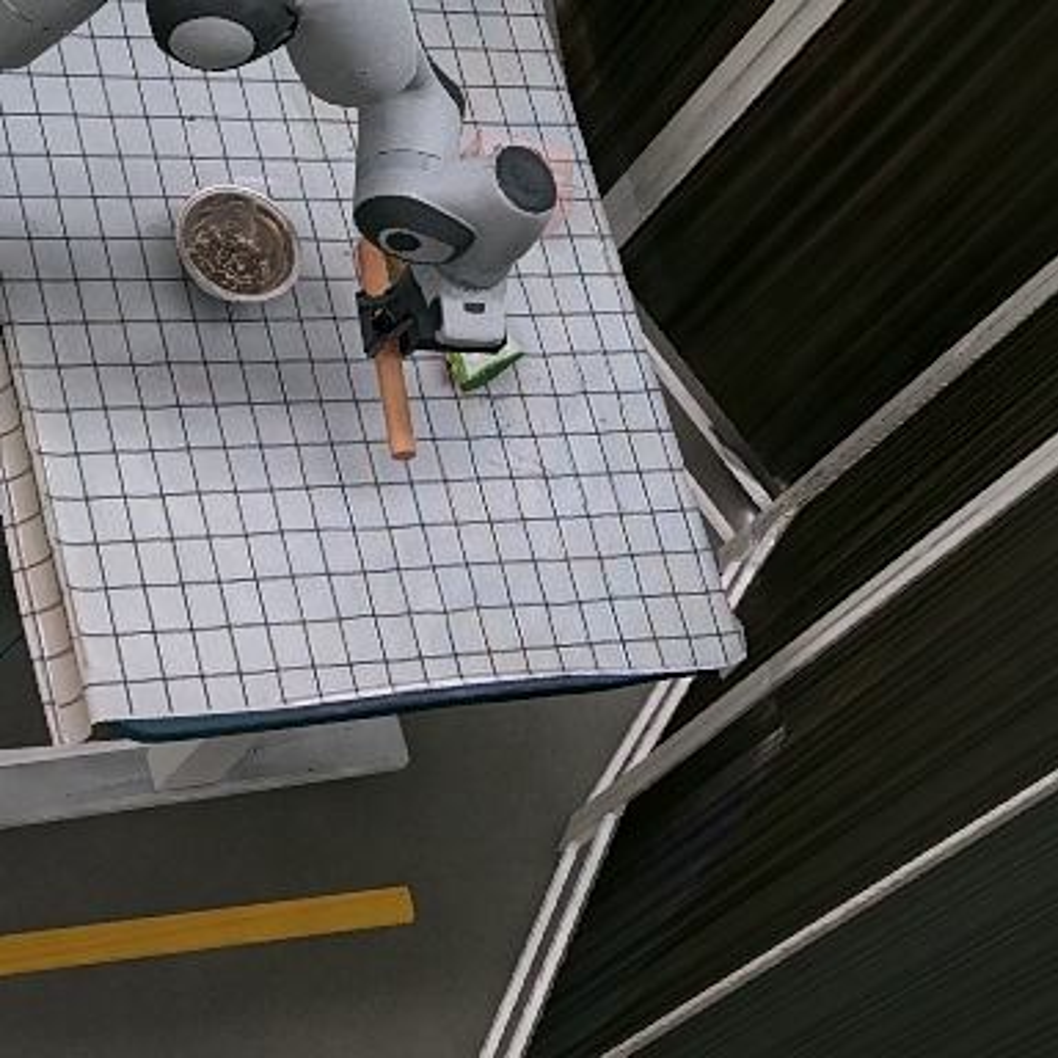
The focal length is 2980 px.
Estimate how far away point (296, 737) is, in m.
3.637
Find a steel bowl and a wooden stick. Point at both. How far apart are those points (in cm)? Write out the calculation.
Steel bowl: pixel (227, 208), depth ≈ 302.4 cm
Wooden stick: pixel (398, 450), depth ≈ 292.6 cm
Difference across the image ≈ 30.9 cm
Depth difference = 302.4 - 292.6 = 9.8 cm
Distance = √(difference across the image² + depth difference²) = √(30.9² + 9.8²) = 32.4 cm
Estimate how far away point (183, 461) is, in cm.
290.7
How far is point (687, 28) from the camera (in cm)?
378.3
